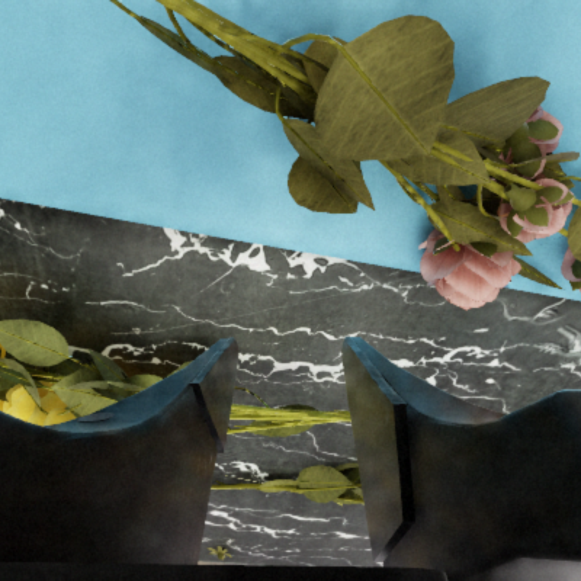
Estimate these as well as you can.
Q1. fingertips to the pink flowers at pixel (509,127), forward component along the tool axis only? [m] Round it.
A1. 0.07 m

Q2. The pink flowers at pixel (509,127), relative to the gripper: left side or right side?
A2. Right

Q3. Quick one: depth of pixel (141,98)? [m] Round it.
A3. 0.19 m

